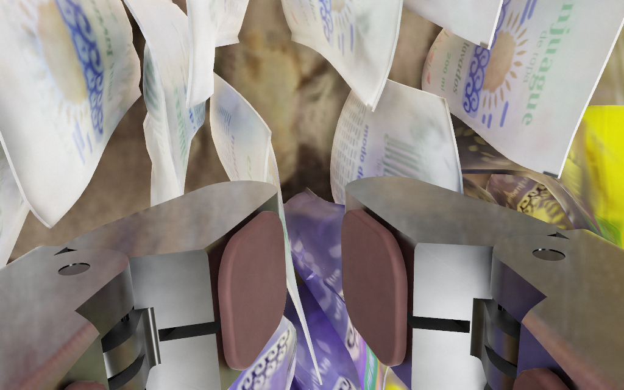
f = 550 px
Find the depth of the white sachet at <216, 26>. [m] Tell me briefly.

Seen from the camera, the white sachet at <216, 26> lies at a depth of 0.20 m.

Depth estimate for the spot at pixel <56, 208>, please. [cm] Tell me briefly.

Looking through the camera, the spot at pixel <56, 208> is about 17 cm away.

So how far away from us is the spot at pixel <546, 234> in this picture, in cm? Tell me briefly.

The depth of the spot at pixel <546, 234> is 10 cm.

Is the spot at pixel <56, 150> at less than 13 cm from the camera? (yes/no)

no

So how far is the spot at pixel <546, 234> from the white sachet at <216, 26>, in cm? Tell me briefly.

The spot at pixel <546, 234> and the white sachet at <216, 26> are 14 cm apart.

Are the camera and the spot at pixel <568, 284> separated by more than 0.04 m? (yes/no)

yes

